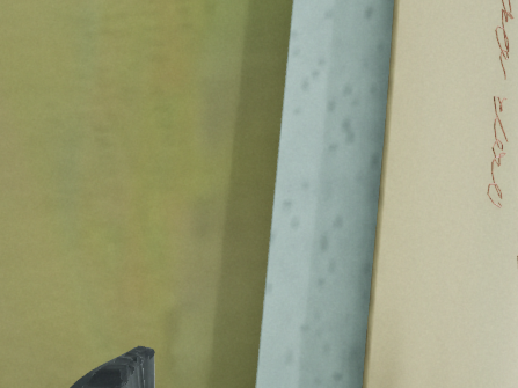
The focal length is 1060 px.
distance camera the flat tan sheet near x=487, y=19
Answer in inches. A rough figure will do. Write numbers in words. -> Eleven inches
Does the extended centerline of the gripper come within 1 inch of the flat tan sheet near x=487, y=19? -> No
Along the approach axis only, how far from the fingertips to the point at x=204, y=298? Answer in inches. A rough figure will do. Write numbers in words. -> Three inches
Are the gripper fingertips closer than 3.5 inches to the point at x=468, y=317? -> Yes
